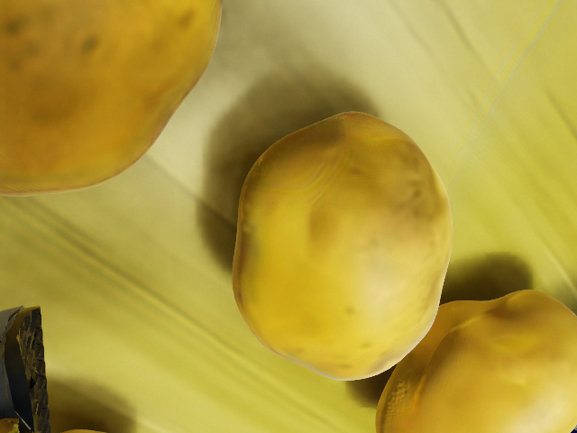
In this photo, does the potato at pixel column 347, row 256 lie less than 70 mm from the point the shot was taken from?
No
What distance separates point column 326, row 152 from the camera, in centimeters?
17.7
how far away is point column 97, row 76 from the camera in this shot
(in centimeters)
12.7
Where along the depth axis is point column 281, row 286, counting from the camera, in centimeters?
18.4
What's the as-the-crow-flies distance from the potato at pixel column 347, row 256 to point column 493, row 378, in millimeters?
95
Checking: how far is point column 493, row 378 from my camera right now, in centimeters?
22.9
